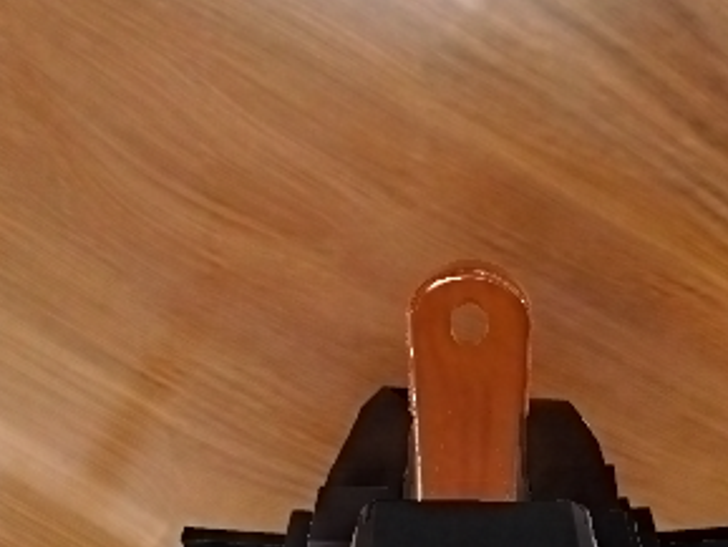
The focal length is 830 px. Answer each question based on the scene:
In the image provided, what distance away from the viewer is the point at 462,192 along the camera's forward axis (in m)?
0.19

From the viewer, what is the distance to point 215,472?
0.803ft

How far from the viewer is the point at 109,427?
0.24 meters

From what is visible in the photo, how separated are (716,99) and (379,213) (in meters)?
0.08

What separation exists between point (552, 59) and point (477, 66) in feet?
0.06

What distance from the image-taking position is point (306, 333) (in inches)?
8.54

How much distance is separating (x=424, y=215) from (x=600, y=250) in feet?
0.14

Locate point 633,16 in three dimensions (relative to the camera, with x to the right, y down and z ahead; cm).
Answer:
(5.8, -5.6, 16.9)

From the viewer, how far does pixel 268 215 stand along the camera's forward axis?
202 millimetres

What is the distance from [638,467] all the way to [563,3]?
0.13 metres

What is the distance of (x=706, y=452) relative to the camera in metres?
0.22

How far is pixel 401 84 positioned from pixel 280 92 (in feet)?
0.09

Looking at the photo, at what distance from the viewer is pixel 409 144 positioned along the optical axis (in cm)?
18.9

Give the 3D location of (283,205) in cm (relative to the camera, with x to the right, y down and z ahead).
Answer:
(-1.9, -1.6, 20.0)

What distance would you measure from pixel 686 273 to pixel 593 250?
0.03m

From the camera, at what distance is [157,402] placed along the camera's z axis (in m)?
0.23

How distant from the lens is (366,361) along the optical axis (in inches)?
8.62

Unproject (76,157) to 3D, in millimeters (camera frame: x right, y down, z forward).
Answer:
(-73, -28, 201)
